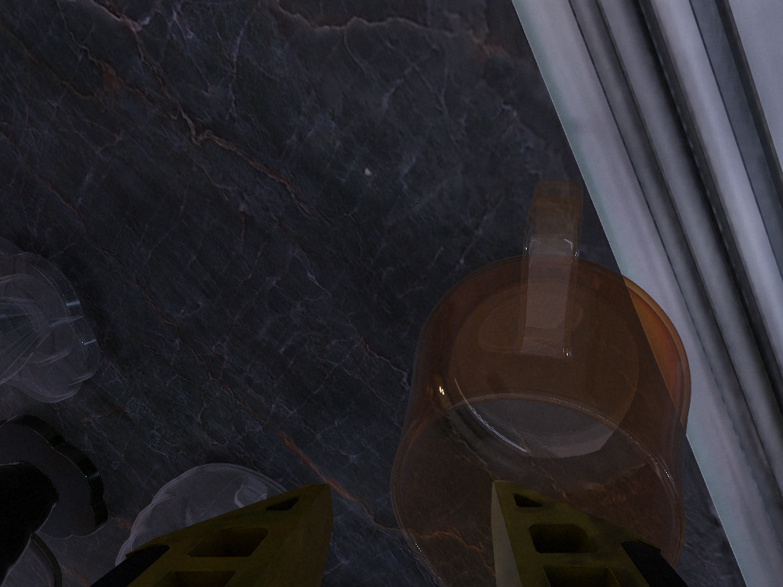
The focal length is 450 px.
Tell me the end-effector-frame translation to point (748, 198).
111 mm to the right / 61 mm up / 72 mm forward.
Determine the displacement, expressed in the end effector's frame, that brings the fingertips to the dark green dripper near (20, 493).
247 mm to the left / 121 mm down / 119 mm forward.
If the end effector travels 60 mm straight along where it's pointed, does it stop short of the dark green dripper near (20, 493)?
Yes.
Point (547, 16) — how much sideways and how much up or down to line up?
45 mm to the right / 121 mm up.
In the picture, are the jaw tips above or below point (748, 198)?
Below.
